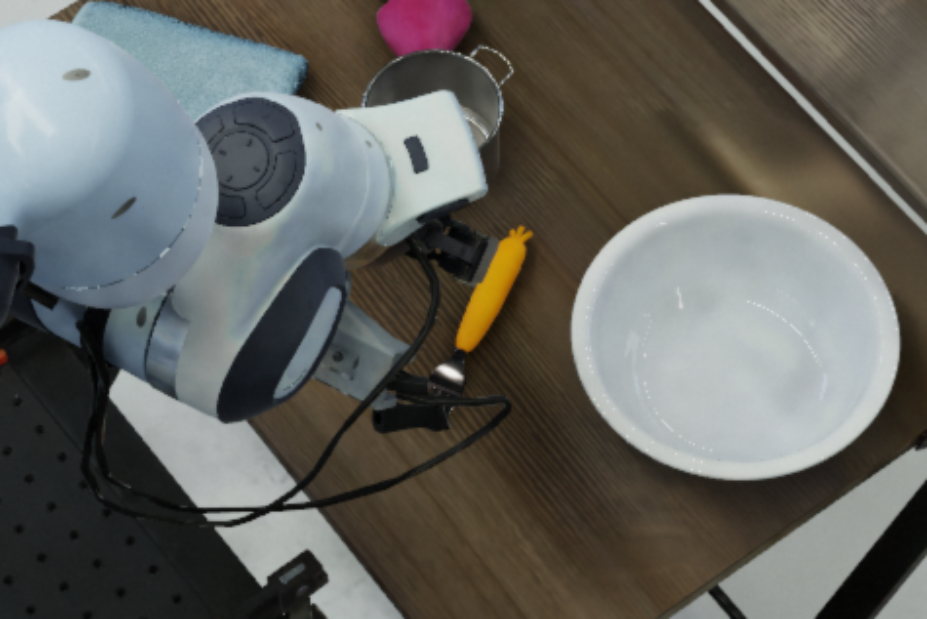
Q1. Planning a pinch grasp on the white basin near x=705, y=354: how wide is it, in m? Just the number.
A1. 0.2

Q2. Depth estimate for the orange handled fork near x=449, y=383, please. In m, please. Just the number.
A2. 2.0

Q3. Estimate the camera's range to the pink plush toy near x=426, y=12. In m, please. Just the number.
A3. 2.1

